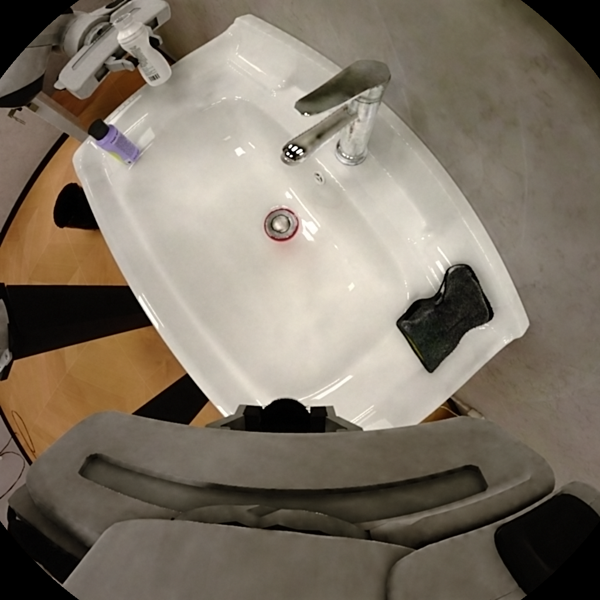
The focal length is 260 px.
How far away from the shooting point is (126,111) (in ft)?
1.09

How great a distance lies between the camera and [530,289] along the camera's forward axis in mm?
275

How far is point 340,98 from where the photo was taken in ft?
0.57

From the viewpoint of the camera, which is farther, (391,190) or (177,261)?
(177,261)

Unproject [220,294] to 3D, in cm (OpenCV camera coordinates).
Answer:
(-13.7, -1.0, 42.8)

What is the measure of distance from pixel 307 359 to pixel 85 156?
603 mm

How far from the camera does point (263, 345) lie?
42.9 cm

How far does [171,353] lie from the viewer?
114.5cm

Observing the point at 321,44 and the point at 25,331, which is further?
the point at 25,331

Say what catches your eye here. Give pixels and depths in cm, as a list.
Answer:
- tap (364, 74): 16.9 cm
- dark towel (455, 309): 32.9 cm
- purple bottle (128, 153): 33.2 cm
- white bottle (150, 61): 20.2 cm

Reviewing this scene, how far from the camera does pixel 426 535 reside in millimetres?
34

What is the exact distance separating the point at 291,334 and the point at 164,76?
0.49 meters

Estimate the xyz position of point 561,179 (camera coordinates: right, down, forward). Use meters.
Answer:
(0.259, -0.120, 0.138)

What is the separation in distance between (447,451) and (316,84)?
0.49 metres

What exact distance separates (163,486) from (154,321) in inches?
13.12

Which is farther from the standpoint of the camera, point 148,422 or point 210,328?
point 210,328

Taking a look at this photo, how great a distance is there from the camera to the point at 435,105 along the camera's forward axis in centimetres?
22.3

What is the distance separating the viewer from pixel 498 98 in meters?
0.14
